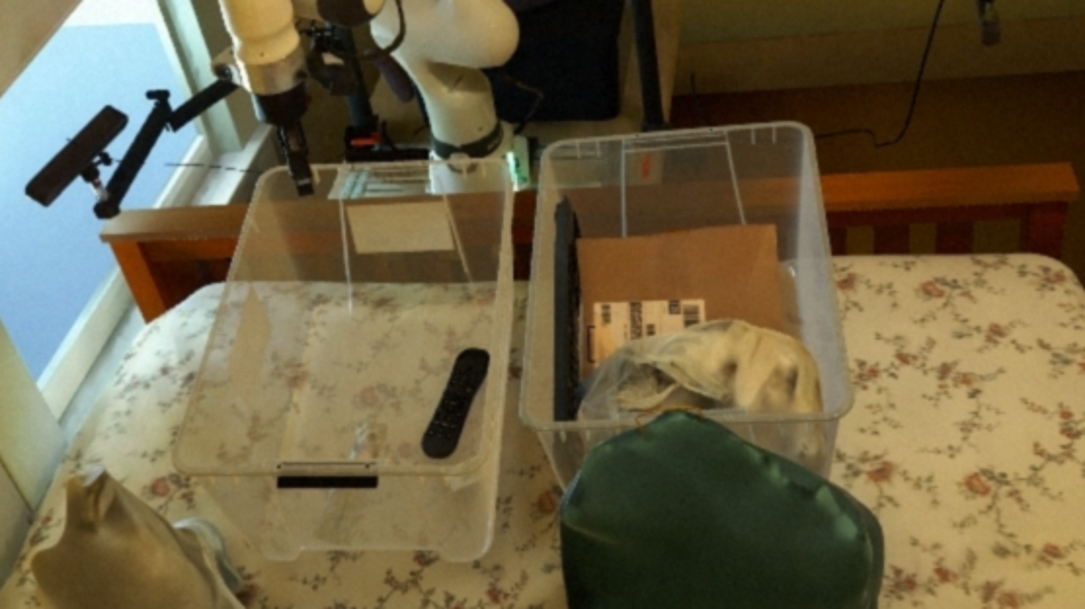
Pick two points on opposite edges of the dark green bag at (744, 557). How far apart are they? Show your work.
Real span ≈ 37.1 cm
Edges: (560, 535), (883, 575)
Span in pixels = √((883 − 560)² + (575 − 535)²) = 325 px
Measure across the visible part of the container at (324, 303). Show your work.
Real span ≈ 57.5 cm
Edges: (327, 550), (363, 150)
Span in pixels = √((363 − 327)² + (550 − 150)²) = 402 px
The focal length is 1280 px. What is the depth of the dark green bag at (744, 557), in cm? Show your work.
Distance from the camera = focal length × real span ÷ span in pixels = 1280 × 37.1 ÷ 325 = 146.1 cm
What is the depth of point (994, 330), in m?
1.82
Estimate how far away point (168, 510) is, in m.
1.81
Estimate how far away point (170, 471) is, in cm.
186.1
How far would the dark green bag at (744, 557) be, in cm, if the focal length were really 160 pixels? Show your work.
Distance from the camera = focal length × real span ÷ span in pixels = 160 × 37.1 ÷ 325 = 18.3 cm
